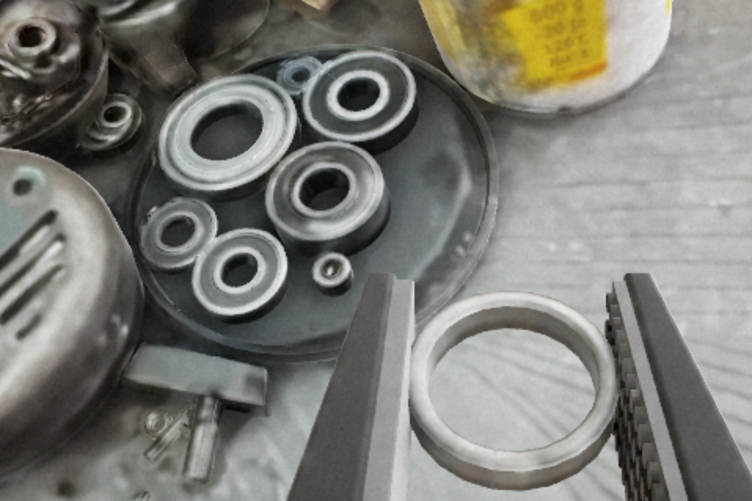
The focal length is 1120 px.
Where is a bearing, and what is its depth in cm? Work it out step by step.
Position in the image: (294, 197)
Edge pixels: (275, 227), (381, 174)
Span in pixels = sqrt((381 - 275)^2 + (227 - 174)^2) = 119 px
True span: about 3.8 cm
Depth = focal length * true span / span in pixels = 1120 * 3.8 / 119 = 35.8 cm
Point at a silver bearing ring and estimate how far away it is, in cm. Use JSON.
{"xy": [423, 412], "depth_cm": 16.1}
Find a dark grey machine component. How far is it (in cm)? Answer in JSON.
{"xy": [182, 3], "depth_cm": 40.4}
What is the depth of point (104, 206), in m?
0.35
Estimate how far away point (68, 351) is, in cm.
32.0
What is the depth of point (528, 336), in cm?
34.8
